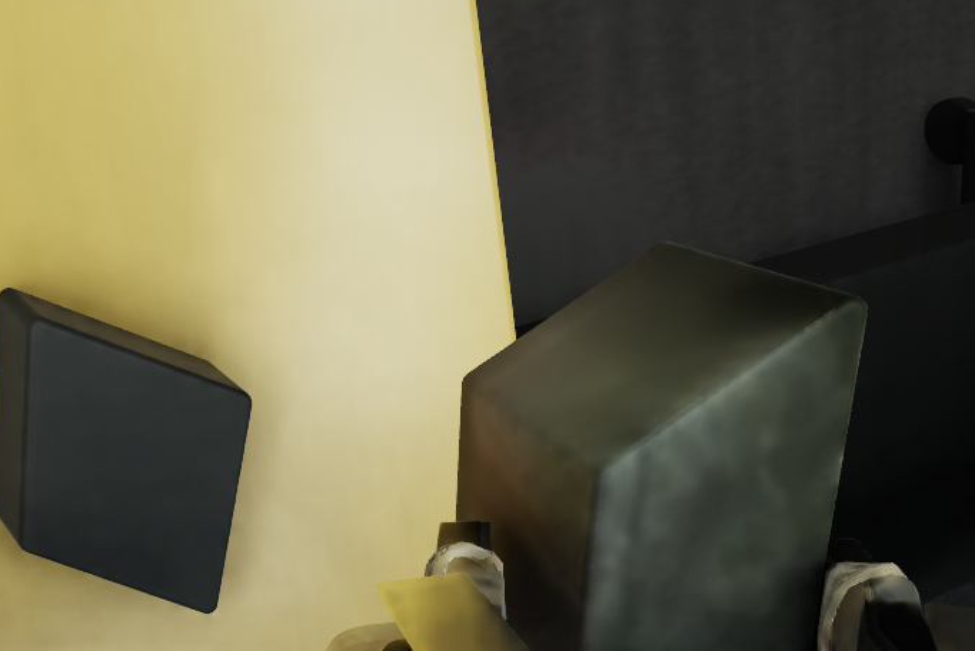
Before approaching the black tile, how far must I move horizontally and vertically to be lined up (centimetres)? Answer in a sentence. To point right at the black tile, I need to shift 9 cm left and 1 cm up.
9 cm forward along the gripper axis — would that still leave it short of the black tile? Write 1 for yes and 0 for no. 0
